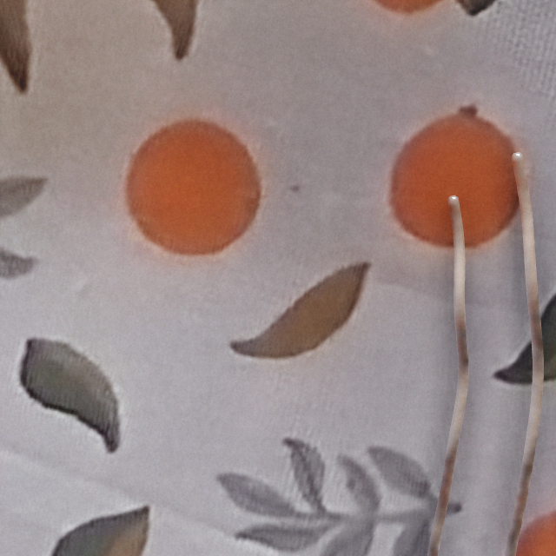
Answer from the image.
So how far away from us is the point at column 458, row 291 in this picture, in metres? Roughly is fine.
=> roughly 0.10 m
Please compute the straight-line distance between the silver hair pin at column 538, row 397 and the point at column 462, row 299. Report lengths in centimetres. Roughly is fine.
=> roughly 2 cm
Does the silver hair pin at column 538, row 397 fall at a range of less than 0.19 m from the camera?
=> yes
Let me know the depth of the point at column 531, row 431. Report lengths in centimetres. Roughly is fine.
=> roughly 10 cm
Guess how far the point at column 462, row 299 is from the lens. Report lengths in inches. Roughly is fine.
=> roughly 4 in
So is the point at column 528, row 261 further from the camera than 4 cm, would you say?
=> yes
